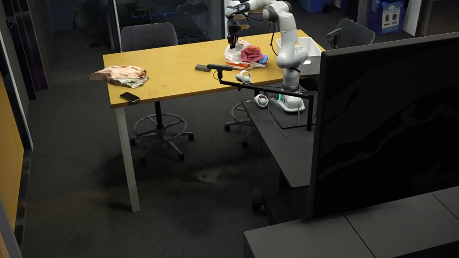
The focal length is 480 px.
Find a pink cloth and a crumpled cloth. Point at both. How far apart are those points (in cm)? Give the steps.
Pink cloth: at (248, 52), depth ≈ 377.0 cm
Crumpled cloth: at (137, 83), depth ≈ 357.7 cm
Difference across the image ≈ 87.0 cm
Depth difference = 377.0 - 357.7 = 19.3 cm
Total distance = sqrt(difference across the image^2 + depth difference^2) = sqrt(87.0^2 + 19.3^2) = 89.1 cm
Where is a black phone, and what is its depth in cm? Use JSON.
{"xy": [127, 95], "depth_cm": 341.6}
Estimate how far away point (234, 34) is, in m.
3.643
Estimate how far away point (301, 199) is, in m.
3.656
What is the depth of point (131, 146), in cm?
468.5
